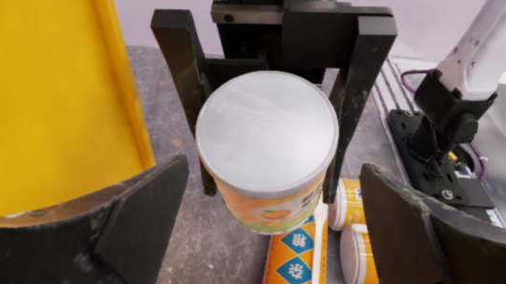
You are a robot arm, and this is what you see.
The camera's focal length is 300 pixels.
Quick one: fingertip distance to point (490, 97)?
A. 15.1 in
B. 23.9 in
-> A.
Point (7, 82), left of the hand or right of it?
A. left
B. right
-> A.
